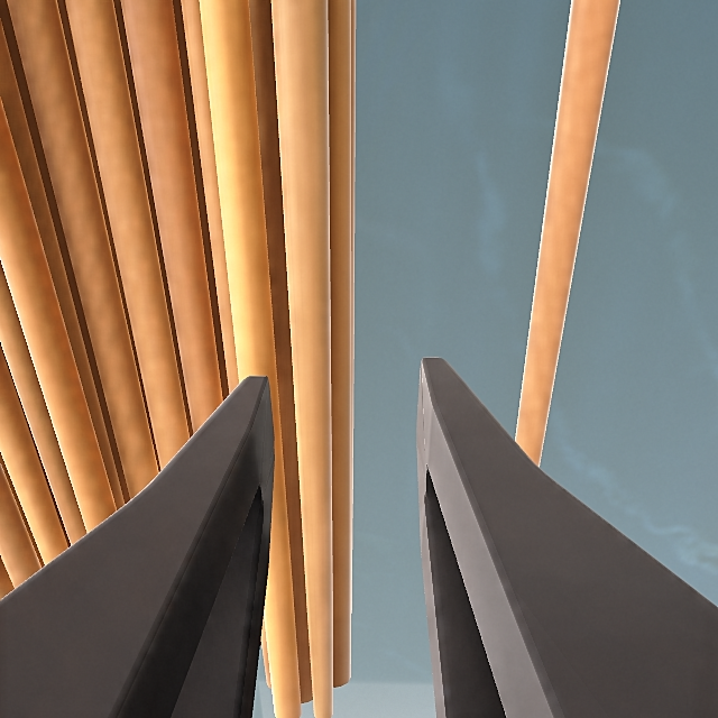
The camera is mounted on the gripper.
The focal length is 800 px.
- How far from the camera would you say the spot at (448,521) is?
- 7.9 cm or so.
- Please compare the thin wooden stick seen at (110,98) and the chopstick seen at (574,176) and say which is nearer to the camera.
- The thin wooden stick sits closer.
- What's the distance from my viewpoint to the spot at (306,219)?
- The depth is 11.7 cm.
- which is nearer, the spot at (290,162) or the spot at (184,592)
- Closer: the spot at (184,592)
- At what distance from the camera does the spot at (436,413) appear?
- That's 8.5 cm.
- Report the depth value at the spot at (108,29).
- Estimated at 10.9 cm.
